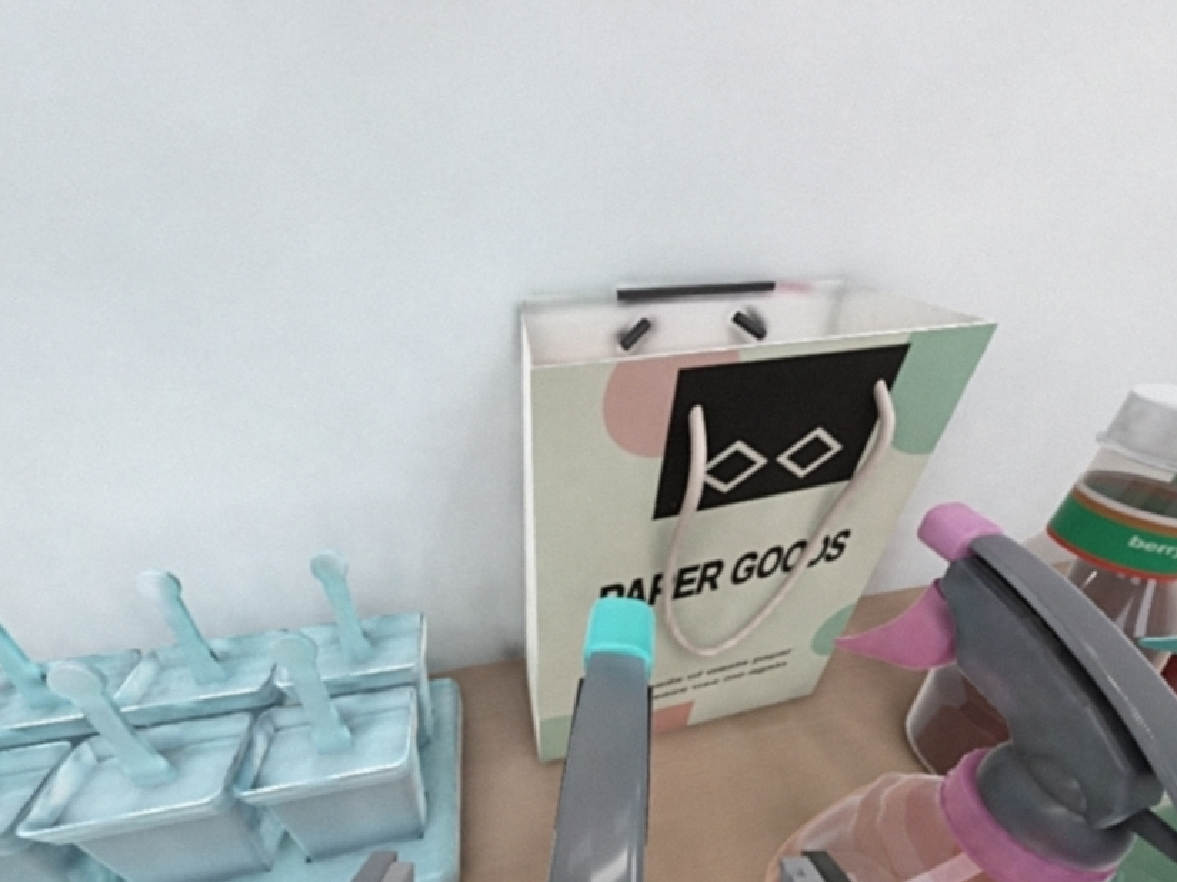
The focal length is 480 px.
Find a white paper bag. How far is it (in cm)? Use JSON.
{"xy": [713, 517], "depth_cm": 17.8}
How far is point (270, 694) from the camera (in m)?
0.209
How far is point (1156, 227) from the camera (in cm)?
27.4
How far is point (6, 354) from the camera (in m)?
0.187
